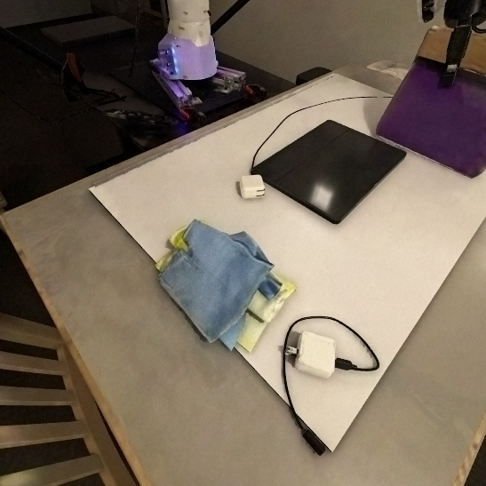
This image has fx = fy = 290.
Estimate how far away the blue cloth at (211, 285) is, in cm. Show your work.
Real span ≈ 14.8 cm
Edges: (187, 316), (251, 236)
Span in pixels = √((251 - 187)² + (316 - 236)²) = 102 px
Distance = focal length · real span / span in pixels = 290 · 14.8 / 102 = 42.1 cm
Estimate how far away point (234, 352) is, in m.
0.394
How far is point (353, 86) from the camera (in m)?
0.940
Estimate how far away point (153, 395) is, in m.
0.358
